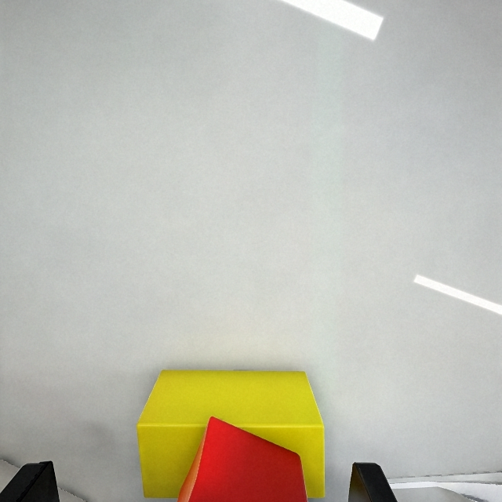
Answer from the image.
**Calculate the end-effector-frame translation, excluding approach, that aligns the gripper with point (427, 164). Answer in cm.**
right: 7.5 / up: 8.9

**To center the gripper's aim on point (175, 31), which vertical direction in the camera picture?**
up

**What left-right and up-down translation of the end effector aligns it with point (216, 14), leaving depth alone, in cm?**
right: 0.2 / up: 13.5

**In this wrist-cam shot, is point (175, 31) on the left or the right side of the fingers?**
left

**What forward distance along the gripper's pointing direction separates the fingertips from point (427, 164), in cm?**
3.1

